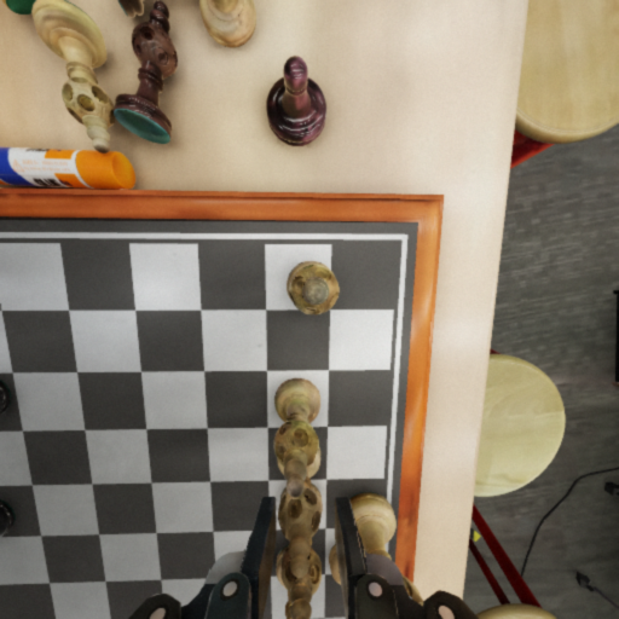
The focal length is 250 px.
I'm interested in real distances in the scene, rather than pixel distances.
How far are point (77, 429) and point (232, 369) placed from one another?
0.109 metres

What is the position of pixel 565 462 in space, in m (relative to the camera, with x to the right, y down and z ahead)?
(1.376, 0.823, 1.327)

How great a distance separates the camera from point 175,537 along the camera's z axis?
0.174 metres

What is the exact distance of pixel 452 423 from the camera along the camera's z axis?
189 mm

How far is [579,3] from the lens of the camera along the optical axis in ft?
1.392

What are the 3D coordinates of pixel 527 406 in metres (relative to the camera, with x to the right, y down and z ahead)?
(0.470, 0.210, 0.531)

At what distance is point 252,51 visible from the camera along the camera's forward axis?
0.491ft

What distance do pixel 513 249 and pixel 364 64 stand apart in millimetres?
1371

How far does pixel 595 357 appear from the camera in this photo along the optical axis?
124.2 cm

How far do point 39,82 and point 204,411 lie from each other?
22.5 cm

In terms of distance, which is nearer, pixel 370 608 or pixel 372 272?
pixel 370 608

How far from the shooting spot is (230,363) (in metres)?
0.156

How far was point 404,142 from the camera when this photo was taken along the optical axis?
0.522 feet

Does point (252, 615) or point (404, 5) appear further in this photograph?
point (404, 5)

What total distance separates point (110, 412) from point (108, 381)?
21 millimetres

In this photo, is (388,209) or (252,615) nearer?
(252,615)

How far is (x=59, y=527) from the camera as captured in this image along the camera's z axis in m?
0.170
